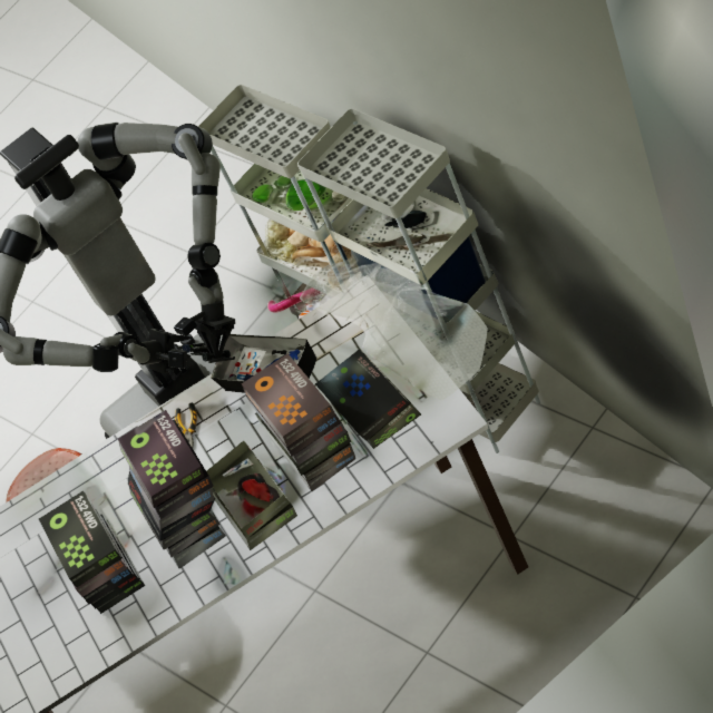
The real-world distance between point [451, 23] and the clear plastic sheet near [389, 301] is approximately 79 cm.
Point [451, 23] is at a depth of 416 cm.
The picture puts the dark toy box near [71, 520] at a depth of 432 cm.
